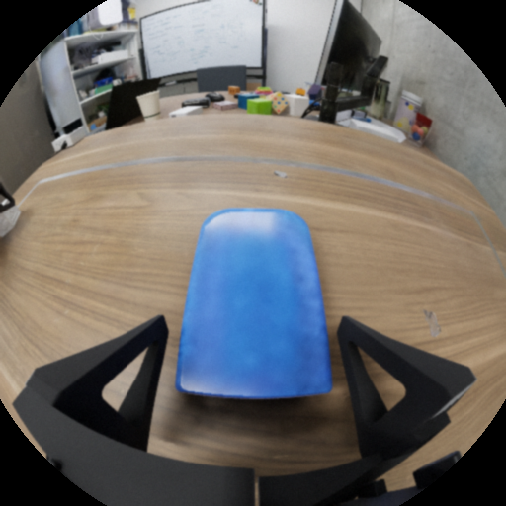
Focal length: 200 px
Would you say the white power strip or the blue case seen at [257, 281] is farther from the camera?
white power strip
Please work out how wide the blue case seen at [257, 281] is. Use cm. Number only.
8.0
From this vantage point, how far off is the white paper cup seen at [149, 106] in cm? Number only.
50.6
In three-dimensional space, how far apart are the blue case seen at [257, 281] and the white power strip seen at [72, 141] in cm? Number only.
77.3
